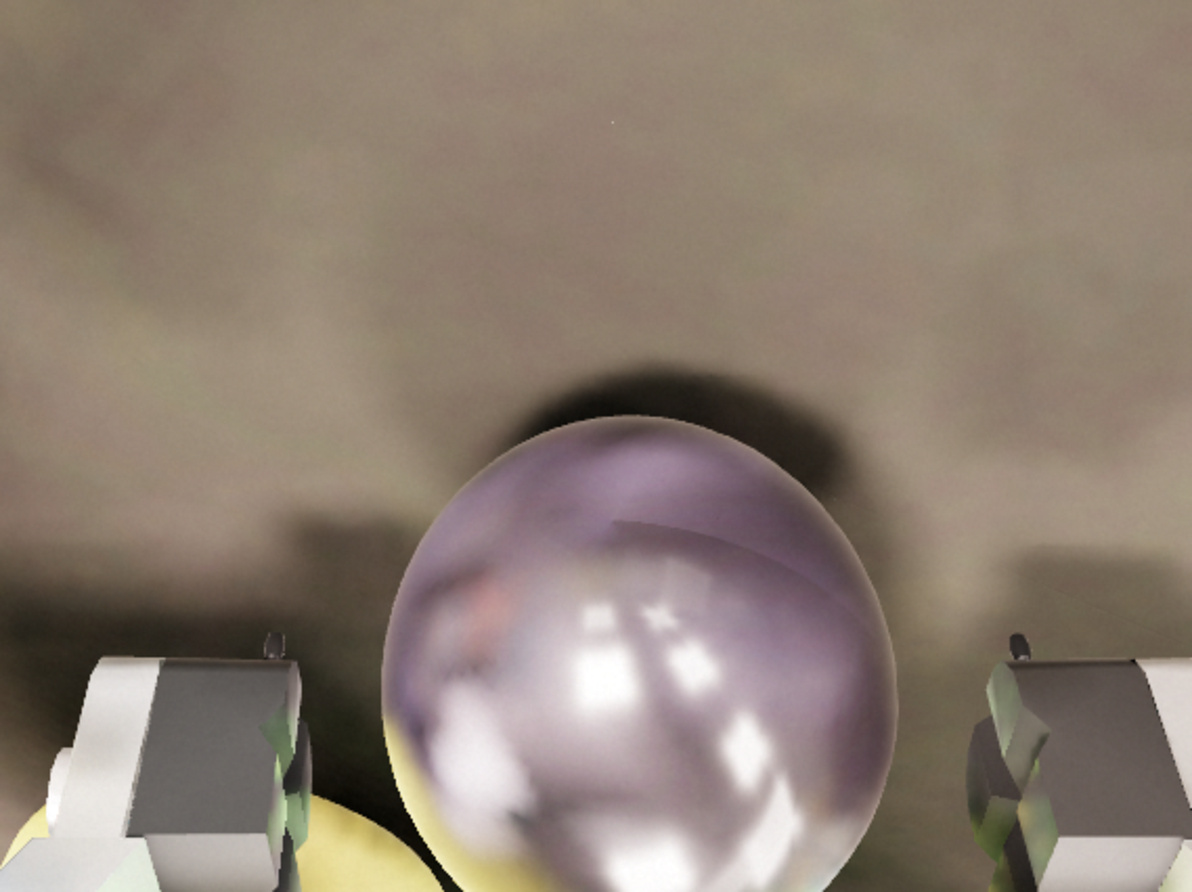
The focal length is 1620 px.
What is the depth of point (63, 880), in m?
0.10
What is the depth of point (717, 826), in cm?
10.7
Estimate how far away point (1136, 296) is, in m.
0.11
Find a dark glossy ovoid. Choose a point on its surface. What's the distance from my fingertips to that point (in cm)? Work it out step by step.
Where the fingertips would meet: pixel (641, 703), depth ~ 12.7 cm
Dark glossy ovoid: pixel (667, 662), depth ~ 10.2 cm
Forward = object depth - fingertip depth = 10.2 - 12.7 = -2.5 cm
Right of the fingertips ~ 0.0 cm
Down from the fingertips ~ -0.6 cm
Total distance = sqrt(forward**2 + right**2 + down**2) = sqrt((-2.5)**2 + 0.0**2 + (-0.6)**2) = 2.6 cm
